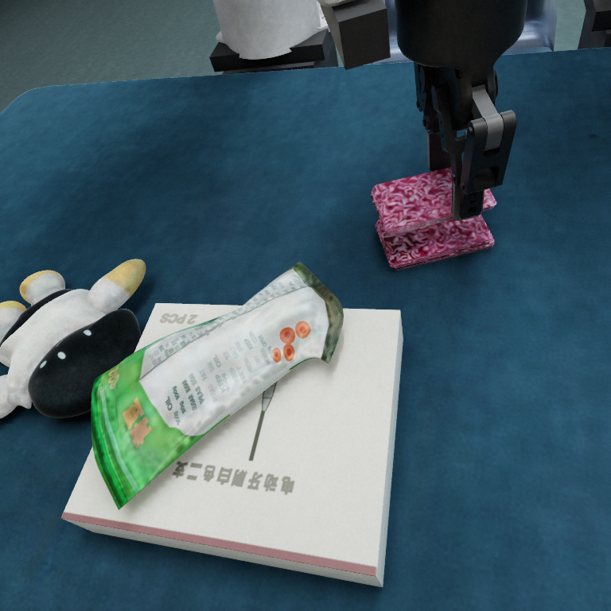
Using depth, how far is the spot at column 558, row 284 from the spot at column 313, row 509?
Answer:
approx. 25.6 cm
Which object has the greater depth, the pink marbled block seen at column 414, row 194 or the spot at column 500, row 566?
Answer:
the pink marbled block seen at column 414, row 194
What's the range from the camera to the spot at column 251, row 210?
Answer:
approx. 51.5 cm
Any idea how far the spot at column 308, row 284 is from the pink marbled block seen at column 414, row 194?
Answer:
approx. 12.3 cm
